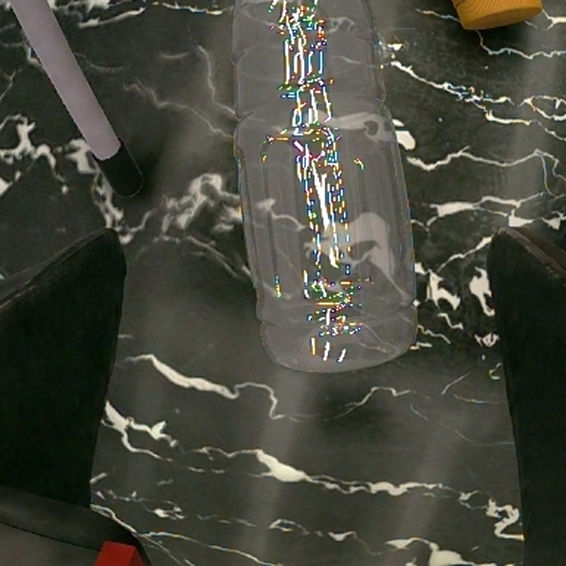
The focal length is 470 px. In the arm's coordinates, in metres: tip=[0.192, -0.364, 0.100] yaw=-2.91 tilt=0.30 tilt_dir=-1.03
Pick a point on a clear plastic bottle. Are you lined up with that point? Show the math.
Clear plastic bottle: pixel (341, 224)
Going straight down, the gripper lands at: (325, 267)
Error right in the picture ≈ 0.005 m
Error up in the picture ≈ 0.013 m
Picture right, in the arm's axes = (cos(yaw), sin(yaw)) = (cos(-2.91), sin(-2.91)) = (-0.973, -0.230)
Picture up, in the arm's axes = (-sin(yaw), cos(yaw)) = (0.230, -0.973)
Move = error right × picture right + error up × picture up = 0.005 × (-0.973, -0.230) + 0.013 × (0.230, -0.973) = (-0.002, -0.014) m
Target = tip + move = (0.192, -0.364) + (-0.002, -0.014) = (0.190, -0.378) m
Length of the move = √((-0.002)² + (-0.014)²) = 0.014 m
Lined up (within 0.02 m)? 0.014 < 0.02, so yes
